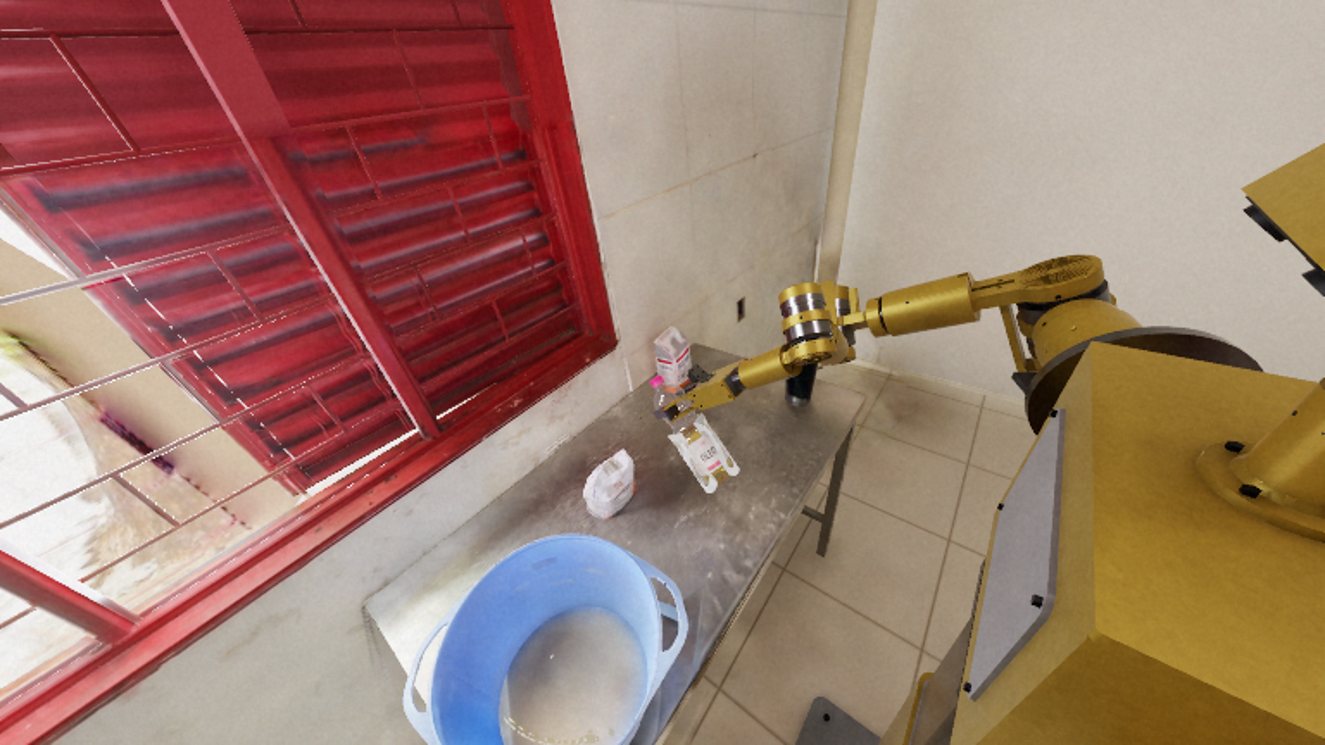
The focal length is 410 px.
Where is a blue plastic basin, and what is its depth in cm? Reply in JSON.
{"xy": [547, 680], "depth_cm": 65.7}
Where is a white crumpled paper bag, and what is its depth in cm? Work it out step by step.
Position in the image: (606, 480)
Opposite edges: (586, 510), (632, 464)
Size in the image = sqrt((632 - 586)^2 + (510 - 464)^2) = 65 px
Physical size ≈ 14.6 cm
Depth = focal length * physical size / size in the image = 410 * 14.6 / 65 = 92.1 cm
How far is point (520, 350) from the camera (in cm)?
109.5
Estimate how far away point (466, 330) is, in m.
0.971
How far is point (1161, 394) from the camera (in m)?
0.317
